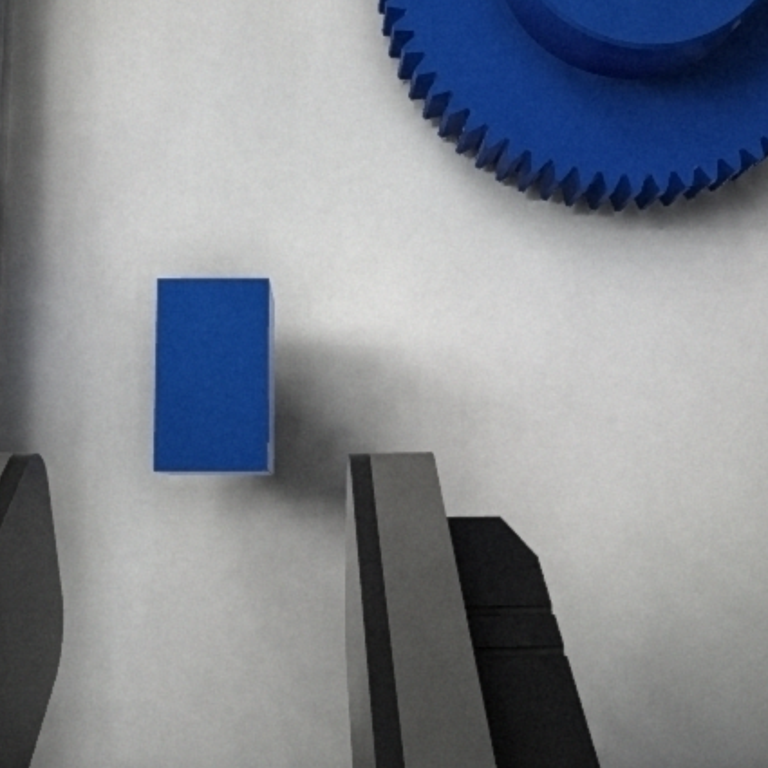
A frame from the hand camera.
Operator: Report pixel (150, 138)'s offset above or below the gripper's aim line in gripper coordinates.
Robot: 1.1 cm up.
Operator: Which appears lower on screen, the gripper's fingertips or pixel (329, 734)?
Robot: Pixel (329, 734).
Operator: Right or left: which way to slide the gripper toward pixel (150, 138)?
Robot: Left.
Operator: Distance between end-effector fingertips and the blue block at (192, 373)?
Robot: About 3.8 cm.
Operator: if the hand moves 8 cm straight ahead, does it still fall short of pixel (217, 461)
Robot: No.
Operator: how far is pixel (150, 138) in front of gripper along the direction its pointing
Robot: About 7.9 cm.
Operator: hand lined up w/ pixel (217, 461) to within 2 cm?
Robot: Yes.
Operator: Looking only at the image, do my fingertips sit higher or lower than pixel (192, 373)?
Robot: Lower.
